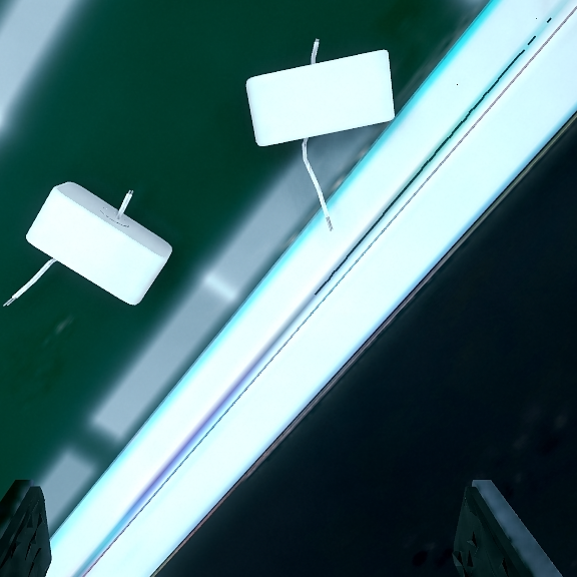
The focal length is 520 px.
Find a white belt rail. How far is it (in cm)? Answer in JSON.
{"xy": [228, 356], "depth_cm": 18.2}
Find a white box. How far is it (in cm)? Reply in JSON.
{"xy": [83, 248], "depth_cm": 15.0}
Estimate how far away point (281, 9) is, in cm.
15.1
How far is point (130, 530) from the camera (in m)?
0.20
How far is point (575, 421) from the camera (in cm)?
19.4
